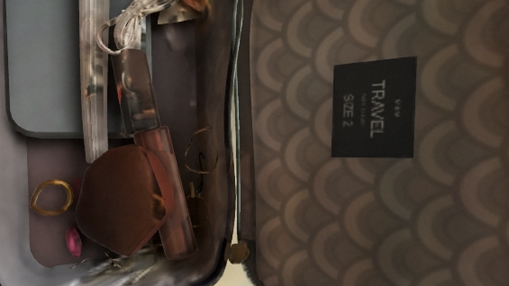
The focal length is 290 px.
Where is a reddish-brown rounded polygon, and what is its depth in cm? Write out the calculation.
Position in the image: (125, 213)
Opposite edges: (86, 235), (160, 161)
Apparent size = √((160 - 86)² + (235 - 161)²) = 105 px
Real size ≈ 5.5 cm
Distance from the camera = focal length × real size / apparent size = 290 × 5.5 / 105 = 15.2 cm
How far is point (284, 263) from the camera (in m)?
0.145
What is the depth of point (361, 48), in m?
0.131
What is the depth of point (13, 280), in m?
0.138
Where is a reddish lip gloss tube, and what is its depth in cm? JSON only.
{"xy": [181, 229], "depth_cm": 16.8}
